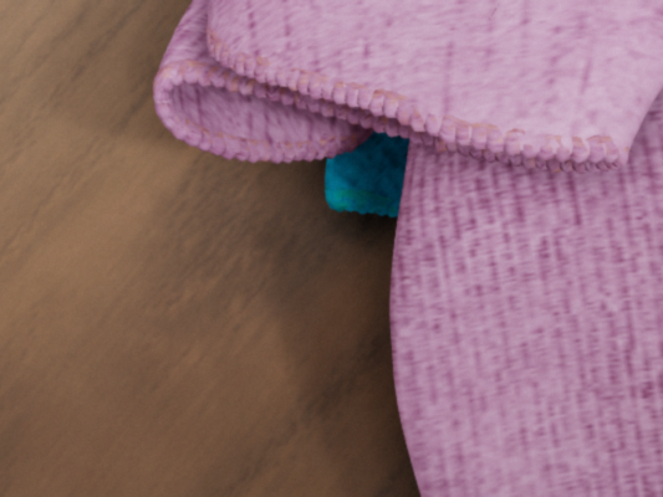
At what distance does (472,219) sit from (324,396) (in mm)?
64

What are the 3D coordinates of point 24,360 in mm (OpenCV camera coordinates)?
(-58, 21, 547)

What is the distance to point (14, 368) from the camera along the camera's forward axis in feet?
1.793

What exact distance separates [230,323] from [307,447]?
0.030m

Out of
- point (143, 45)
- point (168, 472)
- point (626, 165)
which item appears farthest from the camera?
point (143, 45)

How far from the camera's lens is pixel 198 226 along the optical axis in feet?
1.837

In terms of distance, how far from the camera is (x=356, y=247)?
21.90 inches

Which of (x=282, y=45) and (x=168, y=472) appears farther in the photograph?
(x=168, y=472)

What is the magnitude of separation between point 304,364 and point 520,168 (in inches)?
2.98

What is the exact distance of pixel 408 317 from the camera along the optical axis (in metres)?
0.499

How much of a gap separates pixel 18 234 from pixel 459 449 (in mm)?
111

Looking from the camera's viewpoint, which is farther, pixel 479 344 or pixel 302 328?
pixel 302 328

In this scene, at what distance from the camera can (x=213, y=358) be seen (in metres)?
0.546

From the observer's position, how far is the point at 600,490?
49.7cm

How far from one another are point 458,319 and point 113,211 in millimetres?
94

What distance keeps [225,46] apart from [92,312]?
0.073 m

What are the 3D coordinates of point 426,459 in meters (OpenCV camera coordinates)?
(0.016, 0.036, 0.498)

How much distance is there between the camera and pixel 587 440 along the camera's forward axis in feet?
1.627

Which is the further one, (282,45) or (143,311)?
(143,311)

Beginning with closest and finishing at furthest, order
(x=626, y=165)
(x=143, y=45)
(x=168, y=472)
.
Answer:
(x=626, y=165)
(x=168, y=472)
(x=143, y=45)

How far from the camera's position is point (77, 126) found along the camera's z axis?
572 millimetres

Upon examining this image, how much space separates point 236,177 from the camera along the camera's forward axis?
22.24 inches

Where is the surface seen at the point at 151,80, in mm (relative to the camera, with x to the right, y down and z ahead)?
(-36, -33, 577)
